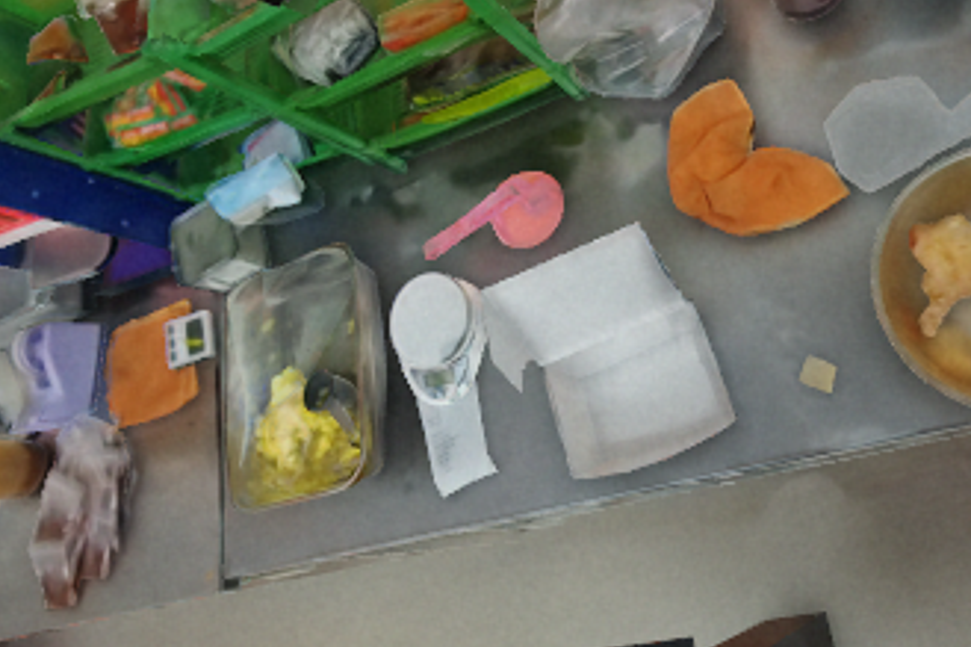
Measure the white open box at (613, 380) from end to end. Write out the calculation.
Physical span: about 22.6 cm
Endpoints: (560, 257), (649, 463)
Span in pixels = sqrt((649 - 560)^2 + (463 - 257)^2) = 224 px
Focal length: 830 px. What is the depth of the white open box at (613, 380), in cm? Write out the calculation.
Depth = focal length * physical span / span in pixels = 830 * 22.6 / 224 = 83.7 cm
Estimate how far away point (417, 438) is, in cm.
97.6
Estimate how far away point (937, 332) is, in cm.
76.2
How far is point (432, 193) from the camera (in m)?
1.076
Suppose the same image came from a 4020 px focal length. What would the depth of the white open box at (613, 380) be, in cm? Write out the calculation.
Depth = focal length * physical span / span in pixels = 4020 * 22.6 / 224 = 405.6 cm
